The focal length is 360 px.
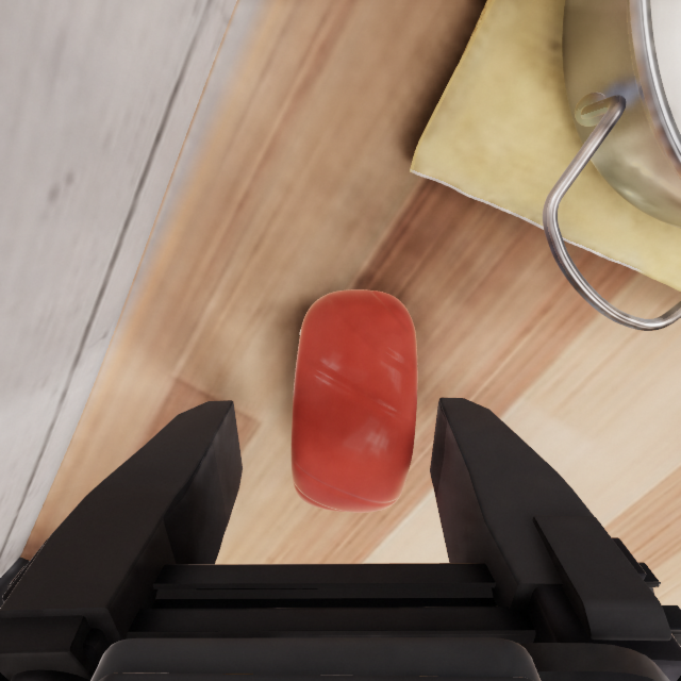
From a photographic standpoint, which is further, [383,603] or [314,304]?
[314,304]

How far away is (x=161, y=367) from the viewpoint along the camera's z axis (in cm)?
10.5

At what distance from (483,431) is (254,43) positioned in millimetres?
96

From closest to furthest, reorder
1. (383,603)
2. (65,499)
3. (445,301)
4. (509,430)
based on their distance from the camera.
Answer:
(383,603) → (509,430) → (445,301) → (65,499)

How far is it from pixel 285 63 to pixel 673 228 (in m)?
0.094

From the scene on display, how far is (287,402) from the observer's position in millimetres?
108

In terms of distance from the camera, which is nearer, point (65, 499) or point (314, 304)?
point (314, 304)

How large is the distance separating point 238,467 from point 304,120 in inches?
3.41

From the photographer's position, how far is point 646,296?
0.310 ft

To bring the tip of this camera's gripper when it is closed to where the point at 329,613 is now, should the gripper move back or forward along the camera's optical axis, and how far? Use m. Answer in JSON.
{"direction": "back", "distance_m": 0.044}

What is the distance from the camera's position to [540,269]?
9.3cm

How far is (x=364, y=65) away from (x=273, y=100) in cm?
2.1

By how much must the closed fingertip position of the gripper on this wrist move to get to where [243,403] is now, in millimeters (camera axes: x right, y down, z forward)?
(-28, -5, 15)

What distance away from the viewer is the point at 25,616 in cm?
4.4

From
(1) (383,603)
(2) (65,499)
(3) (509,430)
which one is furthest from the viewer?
(2) (65,499)

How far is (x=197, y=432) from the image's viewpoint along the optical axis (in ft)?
0.249

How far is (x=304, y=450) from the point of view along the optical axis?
3.14 inches

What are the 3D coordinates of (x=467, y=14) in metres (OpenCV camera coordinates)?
(0.027, -0.068, 0.074)

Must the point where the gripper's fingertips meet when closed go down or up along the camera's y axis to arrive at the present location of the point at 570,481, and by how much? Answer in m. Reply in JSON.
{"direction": "down", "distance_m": 0.022}

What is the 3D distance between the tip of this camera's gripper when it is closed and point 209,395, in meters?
0.042

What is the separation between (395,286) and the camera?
0.095 m

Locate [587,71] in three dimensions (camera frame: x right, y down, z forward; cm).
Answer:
(4.3, -4.6, 6.1)

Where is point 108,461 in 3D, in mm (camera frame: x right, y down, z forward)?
(-77, 40, 118)

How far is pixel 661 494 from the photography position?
4.64 inches

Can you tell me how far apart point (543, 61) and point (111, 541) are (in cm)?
11.2

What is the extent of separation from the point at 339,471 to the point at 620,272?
0.289 ft
